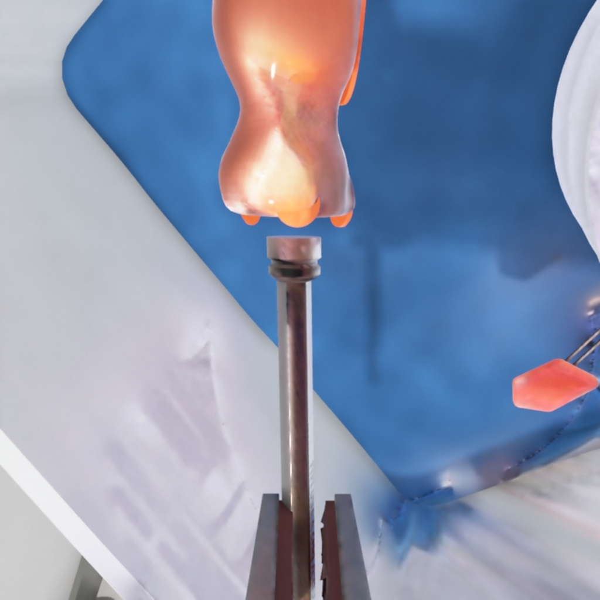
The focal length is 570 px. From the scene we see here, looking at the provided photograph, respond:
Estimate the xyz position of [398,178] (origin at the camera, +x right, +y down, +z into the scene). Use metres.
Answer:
(0.041, -0.051, 0.241)

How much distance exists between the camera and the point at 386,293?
264 mm

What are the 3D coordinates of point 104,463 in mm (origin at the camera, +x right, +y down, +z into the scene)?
(-64, 54, 187)

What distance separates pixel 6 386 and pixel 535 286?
202 mm

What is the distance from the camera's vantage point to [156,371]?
0.225 metres

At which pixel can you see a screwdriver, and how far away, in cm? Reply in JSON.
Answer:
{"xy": [307, 170], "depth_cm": 9.9}

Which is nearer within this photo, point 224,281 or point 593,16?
point 593,16

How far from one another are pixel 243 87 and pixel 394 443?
0.226 meters

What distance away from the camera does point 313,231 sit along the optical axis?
0.861 feet

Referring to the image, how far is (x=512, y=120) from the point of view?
0.221 m

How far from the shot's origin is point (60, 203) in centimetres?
23.3

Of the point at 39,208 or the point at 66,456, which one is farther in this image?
the point at 39,208

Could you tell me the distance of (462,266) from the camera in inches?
9.76

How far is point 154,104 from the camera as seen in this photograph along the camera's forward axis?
10.33 inches

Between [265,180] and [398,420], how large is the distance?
209 millimetres

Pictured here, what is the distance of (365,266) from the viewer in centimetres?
26.2

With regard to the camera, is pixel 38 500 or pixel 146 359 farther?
pixel 146 359
